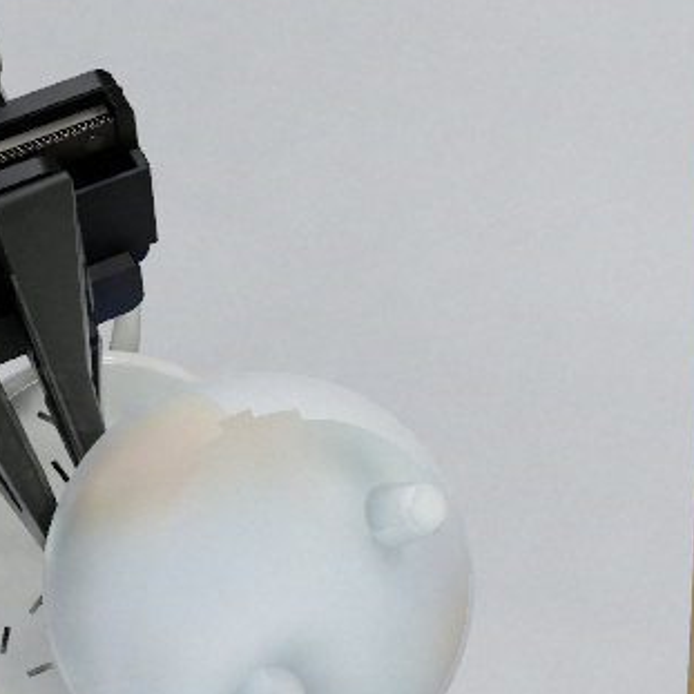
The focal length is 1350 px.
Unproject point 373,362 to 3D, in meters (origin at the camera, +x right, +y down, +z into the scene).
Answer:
(0.010, 0.006, 0.513)

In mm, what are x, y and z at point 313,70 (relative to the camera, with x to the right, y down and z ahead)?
(-15, -119, 587)

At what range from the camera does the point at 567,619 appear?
469 millimetres

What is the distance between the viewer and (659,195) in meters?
0.58

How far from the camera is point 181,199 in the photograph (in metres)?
0.54

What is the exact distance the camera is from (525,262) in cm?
54.8

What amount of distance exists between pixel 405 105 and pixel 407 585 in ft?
1.17

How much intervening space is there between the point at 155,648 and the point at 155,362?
0.17 metres

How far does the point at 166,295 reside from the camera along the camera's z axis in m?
0.51

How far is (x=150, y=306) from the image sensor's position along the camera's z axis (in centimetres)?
51.1

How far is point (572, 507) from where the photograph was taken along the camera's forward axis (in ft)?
1.62

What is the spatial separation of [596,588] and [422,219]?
0.17m

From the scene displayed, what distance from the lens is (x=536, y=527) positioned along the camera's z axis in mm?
486

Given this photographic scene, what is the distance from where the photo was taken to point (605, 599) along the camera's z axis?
0.47 m

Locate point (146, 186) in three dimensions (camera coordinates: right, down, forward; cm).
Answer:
(-5.0, -4.0, 33.7)
